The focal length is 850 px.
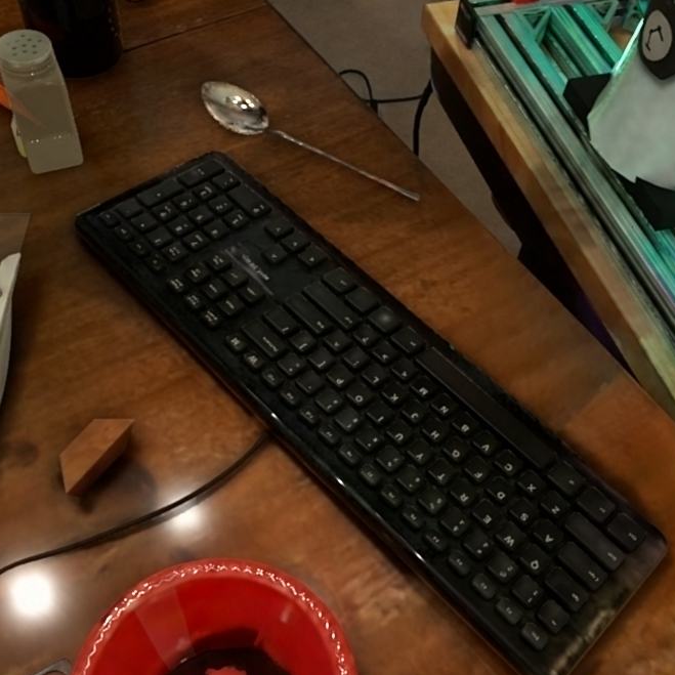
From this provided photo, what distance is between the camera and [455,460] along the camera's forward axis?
542 millimetres

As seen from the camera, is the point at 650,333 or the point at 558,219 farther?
the point at 558,219

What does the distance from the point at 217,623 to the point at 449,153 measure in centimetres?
154.6

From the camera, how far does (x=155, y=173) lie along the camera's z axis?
2.298 ft

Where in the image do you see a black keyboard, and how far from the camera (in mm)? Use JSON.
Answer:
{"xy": [563, 538], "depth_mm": 521}

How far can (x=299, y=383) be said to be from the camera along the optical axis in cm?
56.5

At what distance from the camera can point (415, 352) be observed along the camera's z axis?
1.953ft

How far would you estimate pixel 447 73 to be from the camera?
3.037ft

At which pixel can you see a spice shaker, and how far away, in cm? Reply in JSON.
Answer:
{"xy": [42, 109], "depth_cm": 64.2}

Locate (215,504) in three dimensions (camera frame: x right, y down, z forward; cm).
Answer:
(-7.7, 10.5, 53.6)

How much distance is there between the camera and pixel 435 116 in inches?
76.65

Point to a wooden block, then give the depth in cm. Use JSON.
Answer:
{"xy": [84, 452], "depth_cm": 52.6}

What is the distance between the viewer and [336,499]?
0.54 meters

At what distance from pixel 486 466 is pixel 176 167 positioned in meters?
0.34

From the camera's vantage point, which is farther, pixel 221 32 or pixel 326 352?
pixel 221 32

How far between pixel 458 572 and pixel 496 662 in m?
0.06

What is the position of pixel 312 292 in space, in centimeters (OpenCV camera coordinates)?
(-1.8, -3.2, 61.4)

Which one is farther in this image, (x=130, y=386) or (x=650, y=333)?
(x=650, y=333)

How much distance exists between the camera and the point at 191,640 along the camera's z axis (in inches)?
18.70

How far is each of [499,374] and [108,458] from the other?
10.81 inches
